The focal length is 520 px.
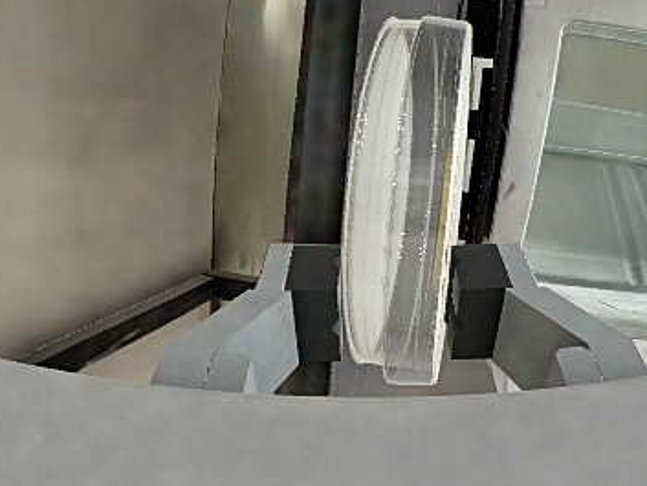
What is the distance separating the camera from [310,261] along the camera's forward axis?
9.6cm

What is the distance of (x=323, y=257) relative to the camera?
3.83 inches

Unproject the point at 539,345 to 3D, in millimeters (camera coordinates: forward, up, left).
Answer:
(81, -18, -36)

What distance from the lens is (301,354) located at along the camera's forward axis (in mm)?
98

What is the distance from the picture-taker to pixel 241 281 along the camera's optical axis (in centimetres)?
36.7

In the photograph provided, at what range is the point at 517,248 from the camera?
9.6cm

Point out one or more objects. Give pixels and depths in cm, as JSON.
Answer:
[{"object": "petri dish", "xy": [440, 153], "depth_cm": 8.7}]

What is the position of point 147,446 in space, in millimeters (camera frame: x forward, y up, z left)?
(51, -22, 19)

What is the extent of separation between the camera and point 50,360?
0.724ft

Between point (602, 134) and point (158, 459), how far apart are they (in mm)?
748

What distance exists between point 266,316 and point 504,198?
424mm

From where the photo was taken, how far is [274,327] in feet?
0.287

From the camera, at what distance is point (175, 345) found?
2.98 inches

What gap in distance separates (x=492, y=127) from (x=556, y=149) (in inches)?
13.46
